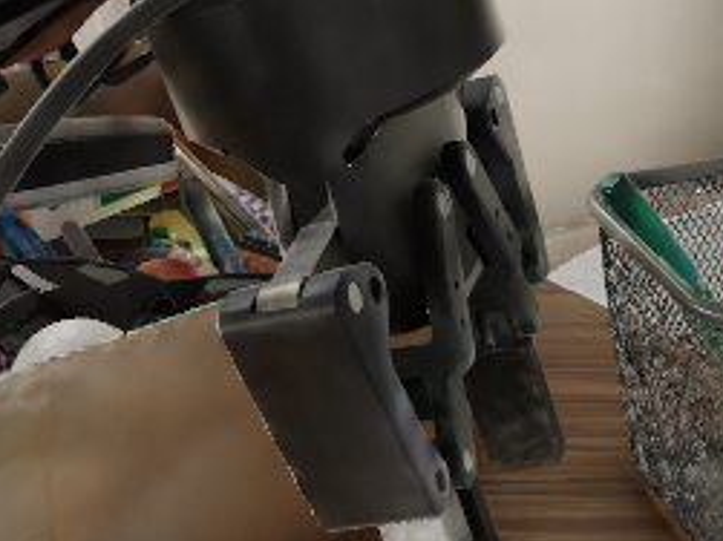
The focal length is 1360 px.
### Tell me the distance from the camera to the brown cardboard box @ x=156, y=473. Use centimeters.
about 39.8 cm

### Please report the distance between the lens and the point at x=214, y=125. Use centimeters.
about 28.8 cm

### Who's closer to the camera, the point at x=15, y=243 or the point at x=470, y=458?
the point at x=470, y=458

### Depth check: which is nearer the camera, the point at x=12, y=119 or the point at x=309, y=30?
the point at x=309, y=30

### Say whether the point at x=381, y=50 sits closer to the lens than the point at x=557, y=539 does.
yep

### Please compute the straight-line distance between the point at x=214, y=125 and the point at x=557, y=539. Use centimeters.
about 22.4 cm

### I need the actual distance from the brown cardboard box @ x=156, y=473 to the point at x=15, y=243, not the on-screen one. Use centimeters.
about 14.3 cm

